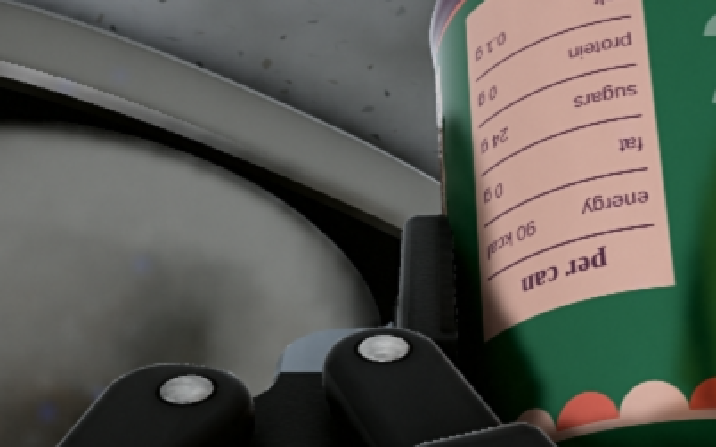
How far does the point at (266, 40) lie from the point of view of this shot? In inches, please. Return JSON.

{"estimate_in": 9.2}

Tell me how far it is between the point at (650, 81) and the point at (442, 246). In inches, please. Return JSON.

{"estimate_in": 1.2}

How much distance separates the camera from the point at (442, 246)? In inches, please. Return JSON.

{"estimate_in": 6.0}

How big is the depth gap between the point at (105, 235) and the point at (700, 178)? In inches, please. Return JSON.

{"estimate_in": 2.9}

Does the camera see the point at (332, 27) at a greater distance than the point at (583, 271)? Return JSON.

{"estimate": true}

